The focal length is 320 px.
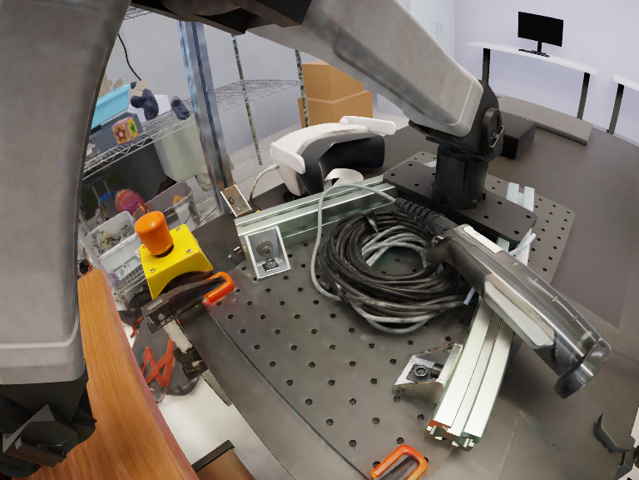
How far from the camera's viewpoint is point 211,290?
33.5 centimetres

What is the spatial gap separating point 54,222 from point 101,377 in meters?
0.266

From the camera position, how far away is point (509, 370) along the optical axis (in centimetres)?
23.9

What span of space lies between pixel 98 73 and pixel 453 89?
0.235 metres

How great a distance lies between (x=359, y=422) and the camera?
21.8 cm

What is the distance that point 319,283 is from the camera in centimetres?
33.8

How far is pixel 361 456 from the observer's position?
196 mm

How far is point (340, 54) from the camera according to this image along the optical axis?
0.154m

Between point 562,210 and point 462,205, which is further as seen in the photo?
point 562,210

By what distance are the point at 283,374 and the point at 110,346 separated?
21.2 cm

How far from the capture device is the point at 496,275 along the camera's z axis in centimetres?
21.6

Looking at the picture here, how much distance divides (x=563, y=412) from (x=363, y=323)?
0.215 m

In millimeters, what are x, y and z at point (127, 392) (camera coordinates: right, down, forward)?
(-191, 152, 250)

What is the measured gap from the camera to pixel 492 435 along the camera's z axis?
197 mm

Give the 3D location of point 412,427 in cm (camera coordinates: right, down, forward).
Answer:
(7.2, 14.5, 20.7)

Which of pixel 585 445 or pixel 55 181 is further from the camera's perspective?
pixel 585 445

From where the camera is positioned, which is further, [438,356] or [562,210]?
[562,210]
